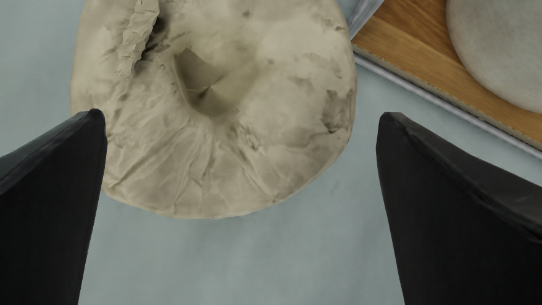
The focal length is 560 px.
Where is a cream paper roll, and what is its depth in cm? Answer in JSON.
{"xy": [210, 81], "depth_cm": 23.8}
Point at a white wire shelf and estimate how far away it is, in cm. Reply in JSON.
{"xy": [365, 12], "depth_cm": 27.0}
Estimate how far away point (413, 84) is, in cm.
32.6
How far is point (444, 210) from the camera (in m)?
0.105
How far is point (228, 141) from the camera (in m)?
0.209
